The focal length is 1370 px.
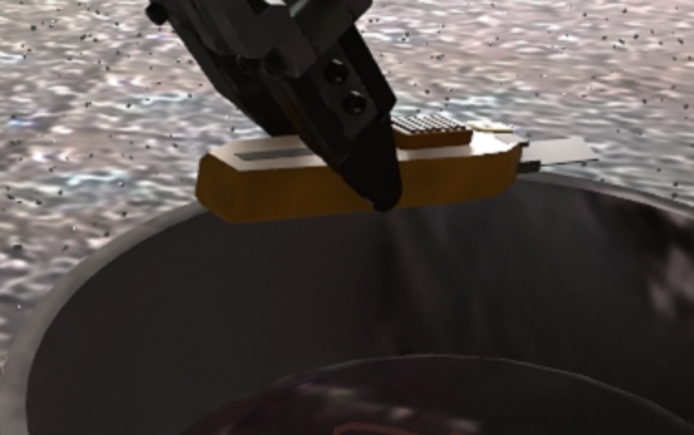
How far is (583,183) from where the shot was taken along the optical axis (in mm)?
434

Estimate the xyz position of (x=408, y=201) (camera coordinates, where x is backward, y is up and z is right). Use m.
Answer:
(-0.343, 0.004, 0.015)

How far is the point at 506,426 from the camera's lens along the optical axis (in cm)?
38.7

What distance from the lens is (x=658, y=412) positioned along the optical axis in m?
0.415

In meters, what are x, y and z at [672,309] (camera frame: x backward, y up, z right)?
(-0.427, -0.029, 0.102)

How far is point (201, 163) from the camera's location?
1.041 ft

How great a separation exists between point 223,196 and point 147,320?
0.102 m

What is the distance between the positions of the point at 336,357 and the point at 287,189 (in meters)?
0.149

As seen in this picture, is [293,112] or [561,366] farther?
[561,366]

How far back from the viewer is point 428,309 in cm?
45.6

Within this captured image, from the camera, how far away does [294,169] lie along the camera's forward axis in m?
0.319

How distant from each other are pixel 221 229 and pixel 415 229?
0.066 m

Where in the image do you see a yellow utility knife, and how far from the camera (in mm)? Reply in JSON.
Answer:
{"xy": [439, 167], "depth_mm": 345}

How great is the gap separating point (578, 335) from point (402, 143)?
0.134 m

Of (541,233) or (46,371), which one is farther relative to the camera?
(541,233)

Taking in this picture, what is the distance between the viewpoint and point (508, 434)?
0.383 m

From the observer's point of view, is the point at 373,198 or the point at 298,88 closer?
the point at 298,88

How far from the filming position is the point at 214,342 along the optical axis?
1.406ft
